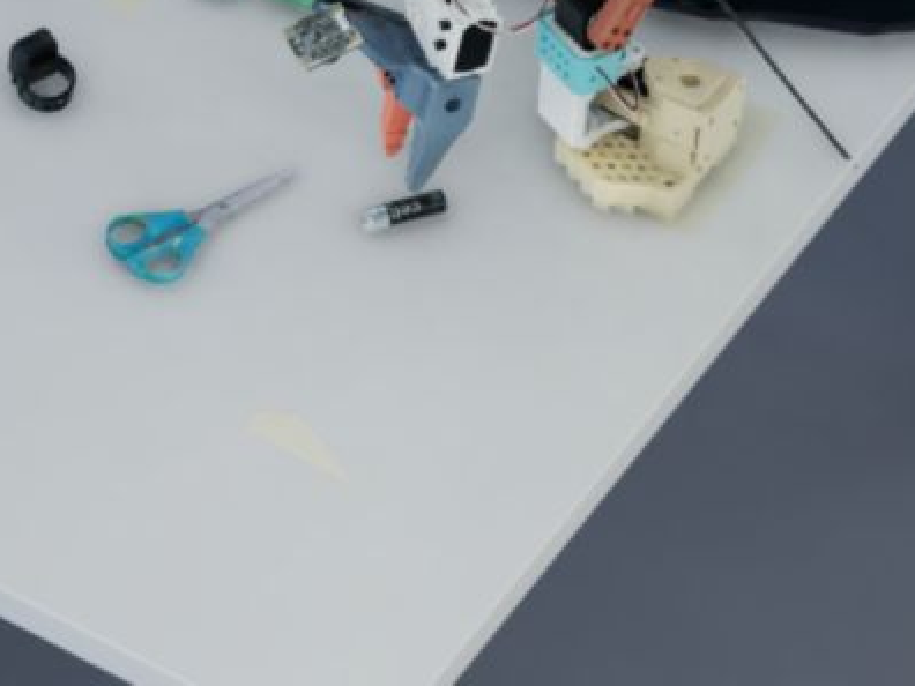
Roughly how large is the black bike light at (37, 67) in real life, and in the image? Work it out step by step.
True size ~ 4.8 cm
Opposite edges: (21, 39), (61, 108)
Size in the image = sqrt((61 - 21)**2 + (108 - 39)**2) = 80 px
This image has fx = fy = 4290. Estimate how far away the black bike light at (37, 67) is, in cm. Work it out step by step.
Distance from the camera = focal length * true size / size in the image = 4290 * 4.8 / 80 = 257.4 cm
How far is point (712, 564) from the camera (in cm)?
338.1
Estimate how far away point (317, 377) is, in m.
2.458
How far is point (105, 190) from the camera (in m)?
2.566
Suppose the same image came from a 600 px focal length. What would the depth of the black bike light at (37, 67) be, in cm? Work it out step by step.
Distance from the camera = focal length * true size / size in the image = 600 * 4.8 / 80 = 36.0 cm
